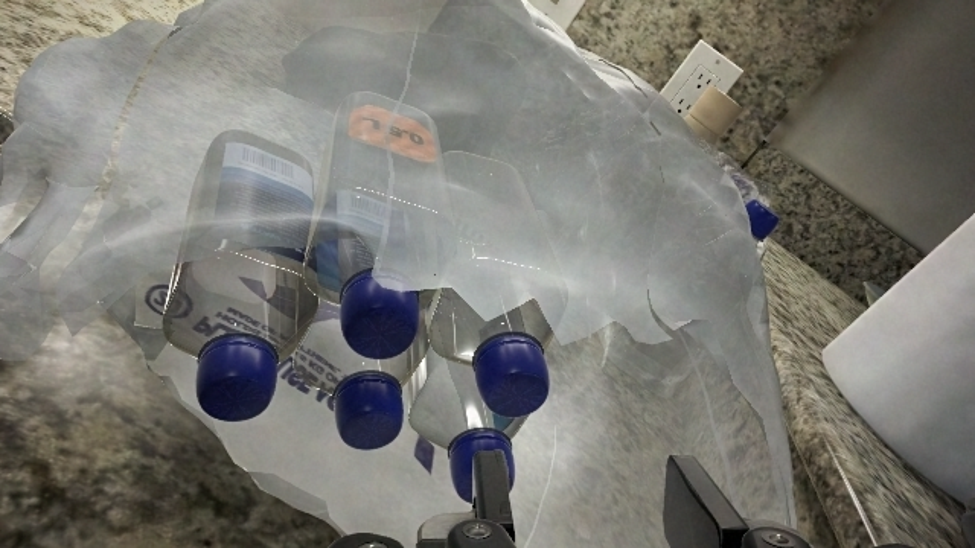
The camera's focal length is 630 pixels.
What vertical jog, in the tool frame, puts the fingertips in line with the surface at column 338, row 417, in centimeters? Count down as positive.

2.3

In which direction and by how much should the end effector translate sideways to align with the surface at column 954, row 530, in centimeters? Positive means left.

-24.2

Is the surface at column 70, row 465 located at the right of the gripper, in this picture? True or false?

False.

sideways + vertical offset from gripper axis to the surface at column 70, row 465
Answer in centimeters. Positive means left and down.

[17.1, 2.2]

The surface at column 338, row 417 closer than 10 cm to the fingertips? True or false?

False.

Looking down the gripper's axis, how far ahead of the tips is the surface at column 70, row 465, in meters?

0.068

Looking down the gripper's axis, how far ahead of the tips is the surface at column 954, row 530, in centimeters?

17.0

